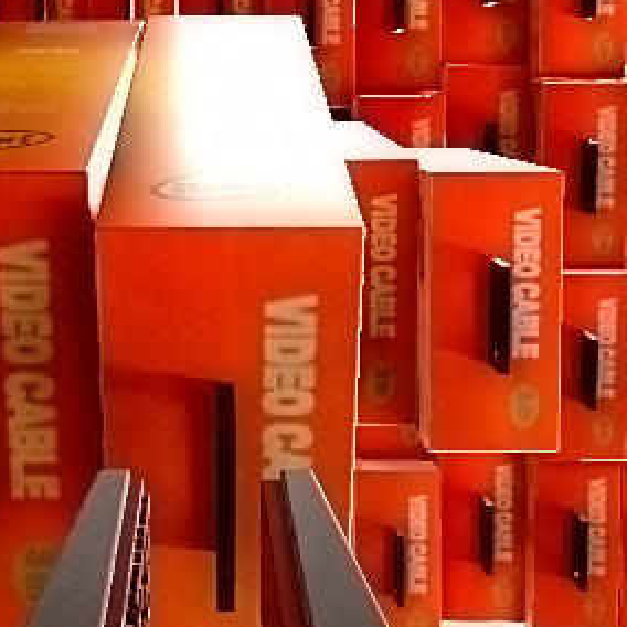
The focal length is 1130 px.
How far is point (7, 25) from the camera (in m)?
0.340
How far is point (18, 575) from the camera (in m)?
0.220
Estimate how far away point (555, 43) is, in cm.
59.0
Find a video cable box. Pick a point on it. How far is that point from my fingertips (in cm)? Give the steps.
Where the fingertips would meet: at (205, 554), depth: about 16.7 cm
Video cable box: at (475, 226), depth: about 39.1 cm
Forward = object depth - fingertip depth = 39.1 - 16.7 = 22.4 cm
Right of the fingertips: about 9.4 cm
Down from the fingertips: about -3.6 cm
Distance = sqrt(forward^2 + right^2 + down^2) = sqrt(22.4^2 + 9.4^2 + (-3.6)^2) = 24.6 cm
